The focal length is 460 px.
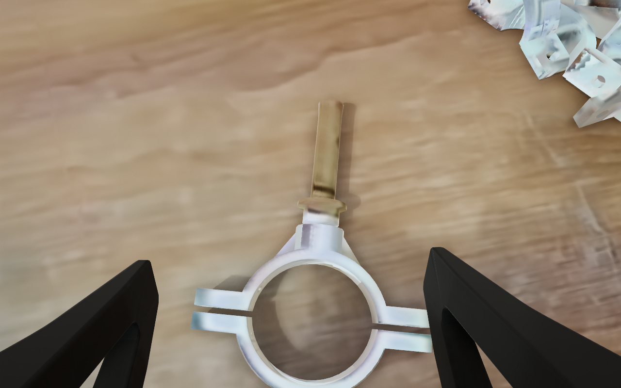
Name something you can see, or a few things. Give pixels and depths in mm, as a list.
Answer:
- white metal clamp (314, 250): 187 mm

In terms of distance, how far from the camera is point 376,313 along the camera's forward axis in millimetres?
181

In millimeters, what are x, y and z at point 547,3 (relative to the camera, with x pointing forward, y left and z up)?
(223, -116, 94)

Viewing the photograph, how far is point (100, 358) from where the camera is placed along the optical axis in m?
0.084

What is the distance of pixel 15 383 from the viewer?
0.063 m

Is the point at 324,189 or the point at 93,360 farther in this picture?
the point at 324,189

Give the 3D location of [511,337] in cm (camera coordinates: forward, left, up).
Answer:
(7.2, -3.2, -2.3)

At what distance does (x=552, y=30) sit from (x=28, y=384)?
0.259m

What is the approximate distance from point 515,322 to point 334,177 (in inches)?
5.25

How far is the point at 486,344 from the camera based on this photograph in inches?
3.19

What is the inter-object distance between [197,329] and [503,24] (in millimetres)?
211

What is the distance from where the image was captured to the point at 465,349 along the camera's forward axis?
0.100m

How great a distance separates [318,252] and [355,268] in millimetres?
16

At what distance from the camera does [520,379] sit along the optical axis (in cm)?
7.0

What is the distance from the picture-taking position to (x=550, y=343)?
0.068 meters

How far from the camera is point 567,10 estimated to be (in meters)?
0.228

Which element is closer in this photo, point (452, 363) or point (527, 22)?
point (452, 363)

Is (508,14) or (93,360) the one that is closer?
(93,360)
